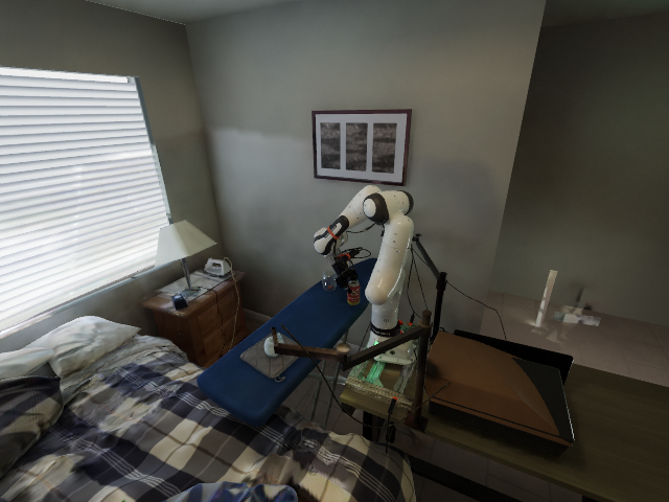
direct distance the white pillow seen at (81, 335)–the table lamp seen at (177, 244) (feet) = 2.3
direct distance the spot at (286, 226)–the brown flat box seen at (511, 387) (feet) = 6.1
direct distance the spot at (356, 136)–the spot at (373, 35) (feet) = 1.7
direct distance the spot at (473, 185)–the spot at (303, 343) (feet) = 4.1
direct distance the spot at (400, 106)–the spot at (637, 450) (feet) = 5.8
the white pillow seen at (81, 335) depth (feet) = 5.3
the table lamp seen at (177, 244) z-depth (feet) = 6.7
